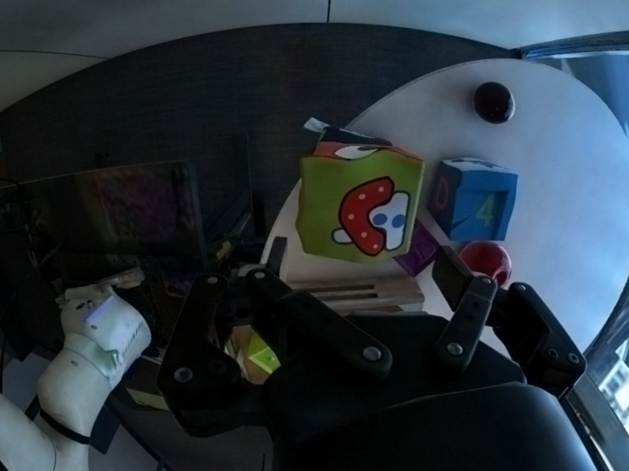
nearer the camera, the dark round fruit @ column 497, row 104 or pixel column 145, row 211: dark round fruit @ column 497, row 104
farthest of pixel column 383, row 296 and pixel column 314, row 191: pixel column 383, row 296
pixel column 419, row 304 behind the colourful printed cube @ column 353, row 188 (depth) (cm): 17
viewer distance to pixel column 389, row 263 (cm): 40
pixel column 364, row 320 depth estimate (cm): 9
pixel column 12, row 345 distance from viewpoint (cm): 51
